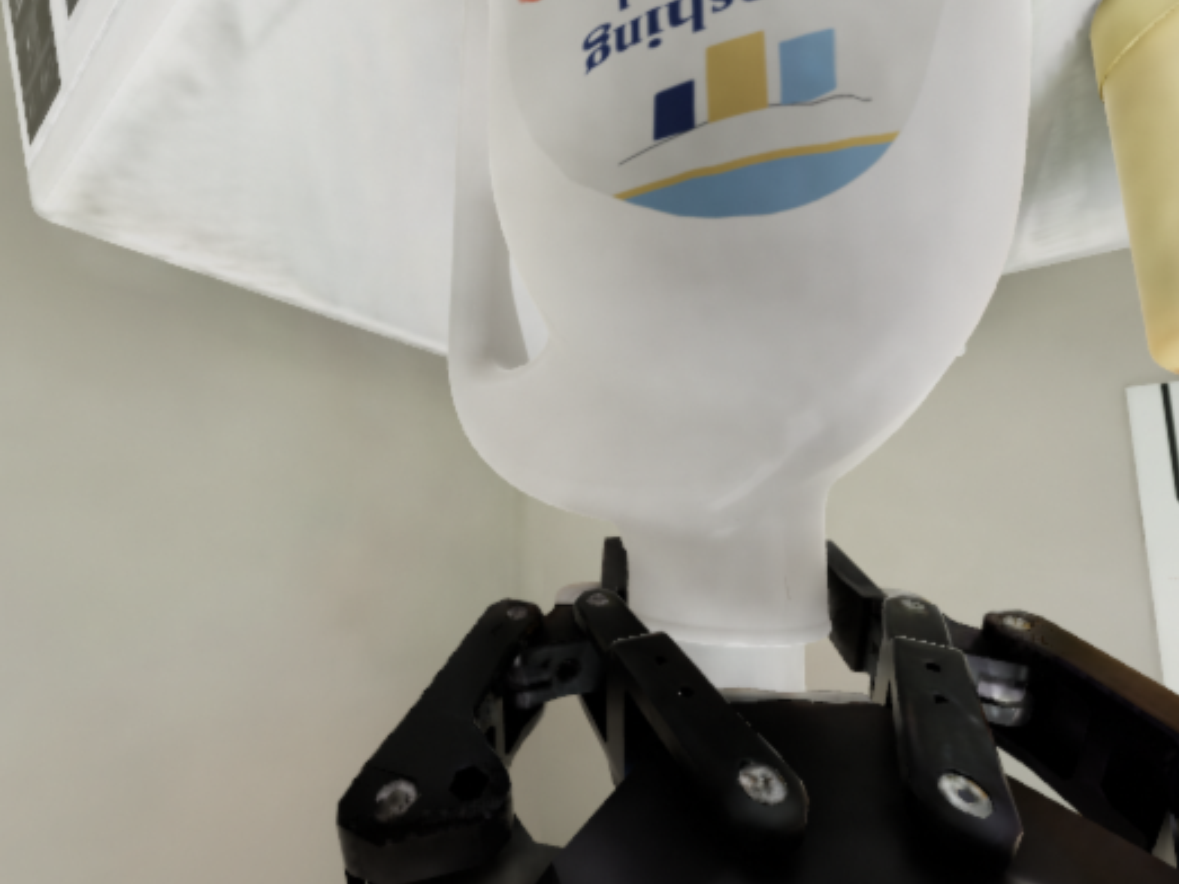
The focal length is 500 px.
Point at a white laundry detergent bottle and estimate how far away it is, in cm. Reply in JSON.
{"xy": [776, 32], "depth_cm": 11.4}
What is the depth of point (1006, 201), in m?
0.106
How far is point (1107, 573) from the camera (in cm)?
59.7
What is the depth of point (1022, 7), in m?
0.108
